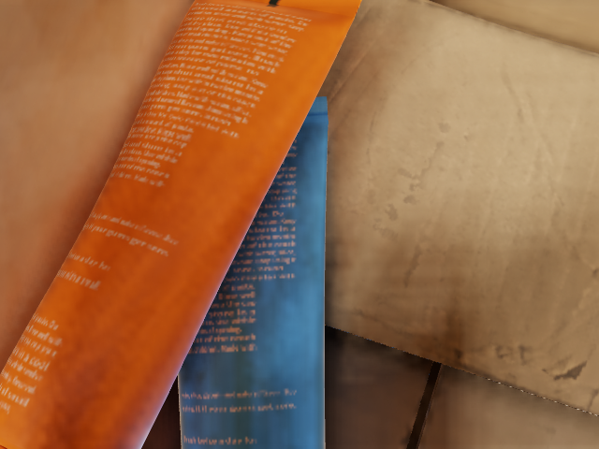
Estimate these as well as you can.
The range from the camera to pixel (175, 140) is 4.8 inches.
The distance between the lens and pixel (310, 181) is 5.6 inches.
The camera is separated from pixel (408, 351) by 5.4 inches.
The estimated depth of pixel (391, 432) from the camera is 5.7 inches.
